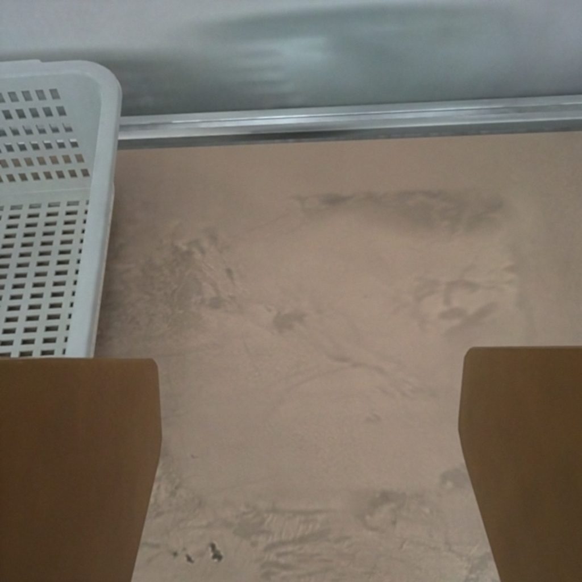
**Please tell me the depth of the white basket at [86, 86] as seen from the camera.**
0.441 meters

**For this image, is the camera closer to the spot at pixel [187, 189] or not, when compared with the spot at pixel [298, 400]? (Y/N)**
N

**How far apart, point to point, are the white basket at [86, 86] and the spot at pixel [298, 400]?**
0.271 meters

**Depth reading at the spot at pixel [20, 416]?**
0.044 meters

